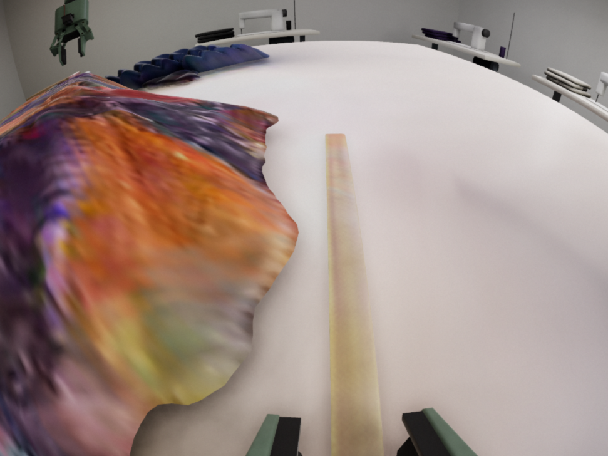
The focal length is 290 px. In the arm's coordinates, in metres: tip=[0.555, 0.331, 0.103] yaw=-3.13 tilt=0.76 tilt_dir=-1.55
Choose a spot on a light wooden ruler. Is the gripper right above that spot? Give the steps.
Light wooden ruler: pixel (354, 446)
Where the gripper would land: (348, 442)
Gap right in the image ≈ 0.002 m
Gap up in the image ≈ -0.002 m
Image right, in the arm's axes = (cos(yaw), sin(yaw)) = (cos(-3.13), sin(-3.13)) = (-1.000, -0.012)
Image up, in the arm's axes = (-sin(yaw), cos(yaw)) = (0.012, -1.000)
Move = gap right * image right + gap up * image up = 0.002 * (-1.000, -0.012) + (-0.002) * (0.012, -1.000) = (-0.002, 0.002) m
Target = tip + move = (0.555, 0.331) + (-0.002, 0.002) = (0.553, 0.333) m
Distance to move = sqrt((-0.002)^2 + 0.002^2) = 0.003 m
Lined up (within 0.02 m)? 0.003 < 0.02, so yes
